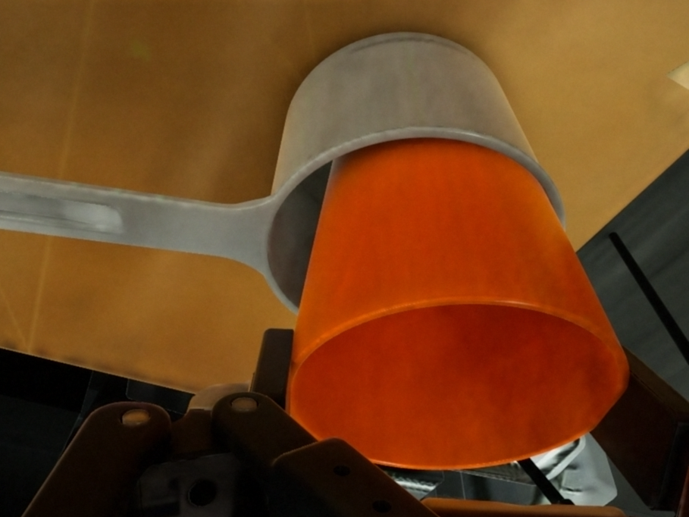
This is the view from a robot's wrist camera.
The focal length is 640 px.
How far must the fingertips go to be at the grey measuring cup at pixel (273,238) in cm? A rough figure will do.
6

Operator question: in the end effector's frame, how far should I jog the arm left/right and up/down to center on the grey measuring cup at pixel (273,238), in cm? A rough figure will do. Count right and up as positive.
[-4, 2]

